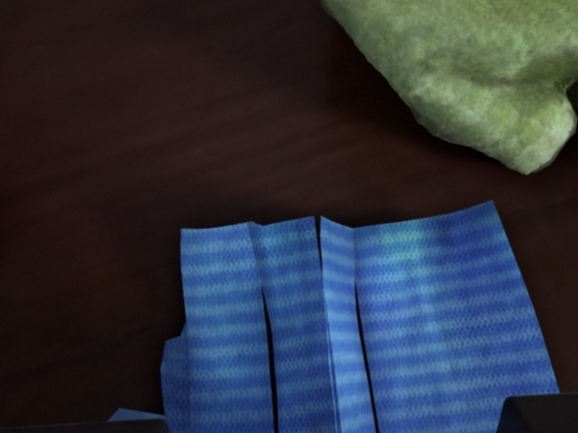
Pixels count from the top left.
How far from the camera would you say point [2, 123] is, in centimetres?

21.5 centimetres

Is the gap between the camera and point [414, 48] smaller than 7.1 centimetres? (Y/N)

N

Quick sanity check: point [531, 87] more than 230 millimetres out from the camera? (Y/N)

N

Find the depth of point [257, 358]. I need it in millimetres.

166 millimetres

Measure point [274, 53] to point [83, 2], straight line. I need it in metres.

0.096 metres

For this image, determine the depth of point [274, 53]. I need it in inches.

8.6 inches

